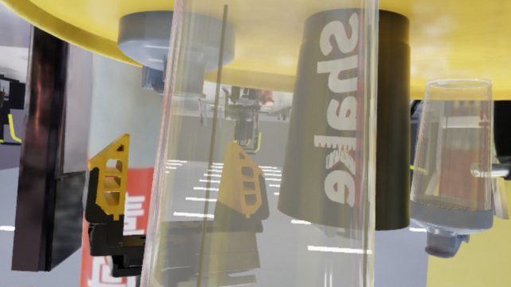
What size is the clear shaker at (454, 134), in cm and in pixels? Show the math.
Real size: about 14.9 cm
Endpoints: (449, 208), (458, 77)
Apparent size = sqrt((458 - 449)^2 + (208 - 77)^2) = 131 px
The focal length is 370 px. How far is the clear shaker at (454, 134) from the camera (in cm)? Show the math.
Distance from the camera = focal length * real size / apparent size = 370 * 14.9 / 131 = 42.1 cm
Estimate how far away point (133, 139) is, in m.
0.498
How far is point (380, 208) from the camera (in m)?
0.213
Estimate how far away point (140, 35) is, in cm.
25.7
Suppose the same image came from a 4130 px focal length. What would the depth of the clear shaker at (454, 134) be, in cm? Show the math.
Distance from the camera = focal length * real size / apparent size = 4130 * 14.9 / 131 = 469.7 cm
